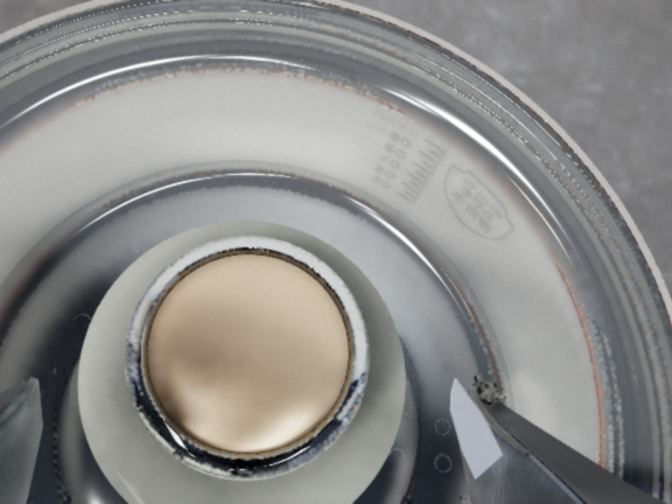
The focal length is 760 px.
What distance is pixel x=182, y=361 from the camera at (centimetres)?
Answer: approximately 13.3 centimetres
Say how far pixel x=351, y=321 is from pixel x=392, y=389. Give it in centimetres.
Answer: approximately 3.1 centimetres
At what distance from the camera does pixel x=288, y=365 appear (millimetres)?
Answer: approximately 135 millimetres
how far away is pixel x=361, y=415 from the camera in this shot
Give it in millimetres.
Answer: approximately 161 millimetres
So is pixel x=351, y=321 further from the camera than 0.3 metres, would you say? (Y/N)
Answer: N
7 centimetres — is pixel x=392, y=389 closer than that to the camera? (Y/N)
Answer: N
